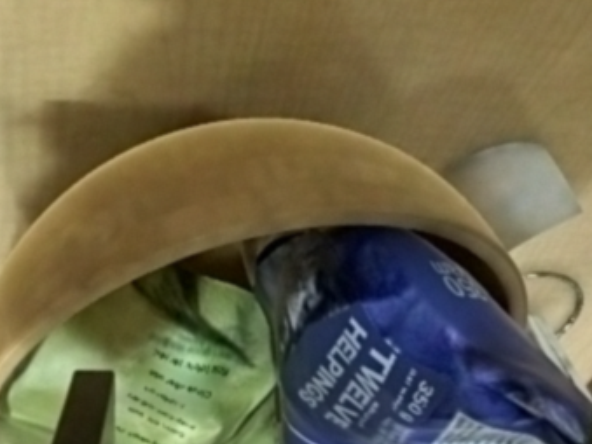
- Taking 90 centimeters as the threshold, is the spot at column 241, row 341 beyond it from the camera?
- No.
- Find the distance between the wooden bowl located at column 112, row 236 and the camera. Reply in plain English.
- In this image, the depth of the wooden bowl located at column 112, row 236 is roughly 34.2 centimeters.
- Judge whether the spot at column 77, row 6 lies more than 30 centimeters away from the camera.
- Yes.
